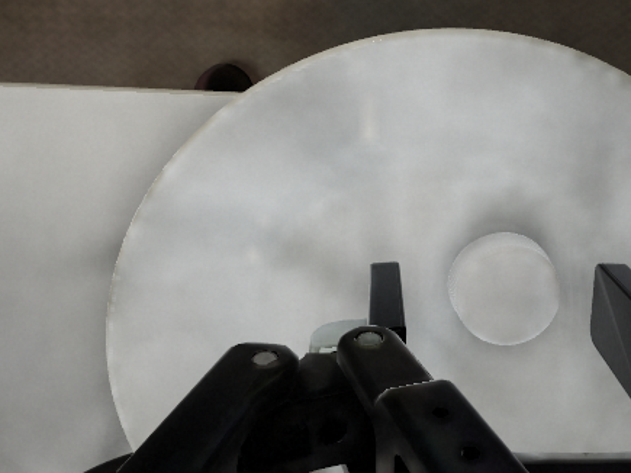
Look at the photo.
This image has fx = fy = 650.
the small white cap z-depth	16.9 cm
